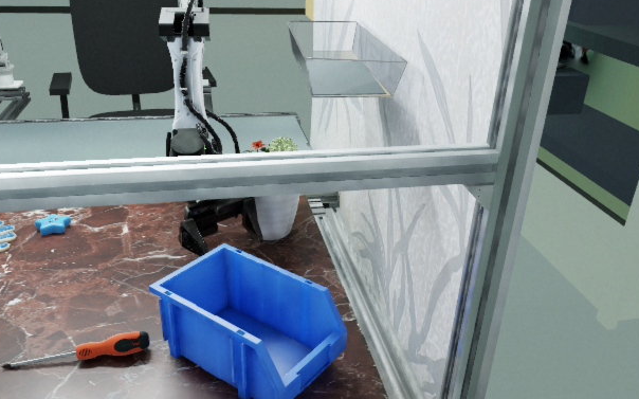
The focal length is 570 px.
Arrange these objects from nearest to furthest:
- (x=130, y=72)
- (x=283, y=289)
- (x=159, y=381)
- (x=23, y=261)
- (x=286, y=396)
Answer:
(x=286, y=396) < (x=159, y=381) < (x=283, y=289) < (x=23, y=261) < (x=130, y=72)

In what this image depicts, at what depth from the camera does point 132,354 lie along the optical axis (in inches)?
33.07

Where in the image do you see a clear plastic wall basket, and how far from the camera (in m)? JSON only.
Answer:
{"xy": [354, 57], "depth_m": 1.079}

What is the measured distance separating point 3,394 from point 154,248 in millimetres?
392

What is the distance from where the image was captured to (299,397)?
776 millimetres

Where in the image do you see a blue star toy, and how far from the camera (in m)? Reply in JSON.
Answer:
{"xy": [52, 220], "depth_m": 1.144}

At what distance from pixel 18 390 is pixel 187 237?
34.2 cm

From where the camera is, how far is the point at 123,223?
118.3 cm

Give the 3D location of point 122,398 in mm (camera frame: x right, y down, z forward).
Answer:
(-262, 264, 763)

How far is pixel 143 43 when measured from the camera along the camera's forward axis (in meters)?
2.62

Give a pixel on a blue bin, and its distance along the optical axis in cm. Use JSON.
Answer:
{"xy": [298, 337], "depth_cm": 86.3}

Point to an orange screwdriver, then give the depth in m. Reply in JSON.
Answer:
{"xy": [83, 351], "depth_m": 0.816}

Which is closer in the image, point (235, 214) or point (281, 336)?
point (281, 336)

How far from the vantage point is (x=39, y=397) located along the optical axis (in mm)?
760

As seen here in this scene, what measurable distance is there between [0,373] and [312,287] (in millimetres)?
448

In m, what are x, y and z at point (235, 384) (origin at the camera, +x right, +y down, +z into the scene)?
(-0.114, 0.252, 0.779)

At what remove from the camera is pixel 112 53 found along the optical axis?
2596 millimetres

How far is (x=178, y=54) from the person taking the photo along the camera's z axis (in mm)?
1059

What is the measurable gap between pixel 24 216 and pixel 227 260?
0.55 metres

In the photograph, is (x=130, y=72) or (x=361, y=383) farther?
(x=130, y=72)

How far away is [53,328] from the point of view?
884 mm
